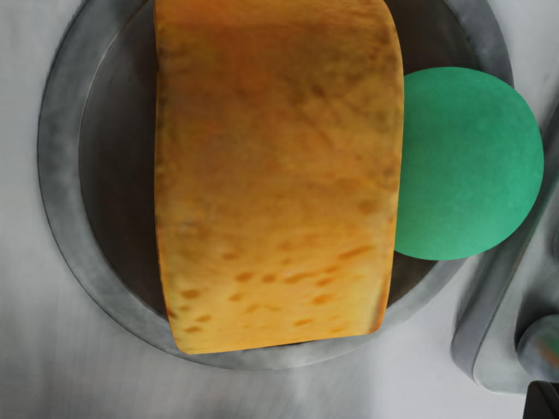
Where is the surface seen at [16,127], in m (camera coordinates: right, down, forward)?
(-0.077, -0.024, 0.181)

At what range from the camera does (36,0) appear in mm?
170

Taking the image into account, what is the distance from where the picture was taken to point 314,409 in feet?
0.842

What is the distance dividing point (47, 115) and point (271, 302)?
86mm

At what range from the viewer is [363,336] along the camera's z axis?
0.247 meters

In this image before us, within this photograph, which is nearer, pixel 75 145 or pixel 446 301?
pixel 75 145

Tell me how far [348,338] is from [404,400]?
0.049 meters

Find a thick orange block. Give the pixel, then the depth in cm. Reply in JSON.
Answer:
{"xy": [278, 126], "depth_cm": 14.2}

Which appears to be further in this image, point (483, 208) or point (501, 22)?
point (501, 22)

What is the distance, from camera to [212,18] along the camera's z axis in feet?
0.501

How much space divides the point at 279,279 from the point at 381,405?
14.0 centimetres

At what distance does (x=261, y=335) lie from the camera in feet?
0.544

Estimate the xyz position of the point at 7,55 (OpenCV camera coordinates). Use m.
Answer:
(-0.075, -0.043, 0.173)

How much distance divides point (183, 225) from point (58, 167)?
0.215ft

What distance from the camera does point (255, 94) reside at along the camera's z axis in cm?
14.2

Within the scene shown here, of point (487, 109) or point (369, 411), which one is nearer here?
point (487, 109)

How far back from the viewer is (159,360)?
0.743 ft

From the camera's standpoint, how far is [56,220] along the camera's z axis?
0.194 metres
